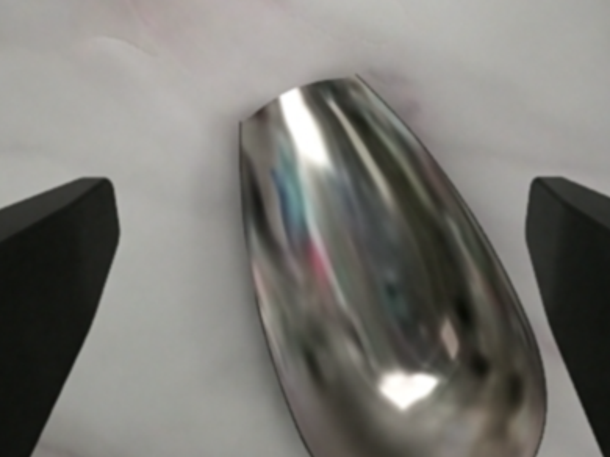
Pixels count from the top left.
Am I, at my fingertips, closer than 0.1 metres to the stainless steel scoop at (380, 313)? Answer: No
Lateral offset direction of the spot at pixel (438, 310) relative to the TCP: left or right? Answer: I'd say right.
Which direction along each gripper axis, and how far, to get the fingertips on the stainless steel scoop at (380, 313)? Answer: It's 2.1 centimetres right, 13.7 centimetres down and 15.3 centimetres forward in the gripper's frame.
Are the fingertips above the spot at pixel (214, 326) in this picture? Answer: Yes.
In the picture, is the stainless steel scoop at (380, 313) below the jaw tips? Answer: Yes.
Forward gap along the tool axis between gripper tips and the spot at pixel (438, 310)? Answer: The spot at pixel (438, 310): 15.2 centimetres.
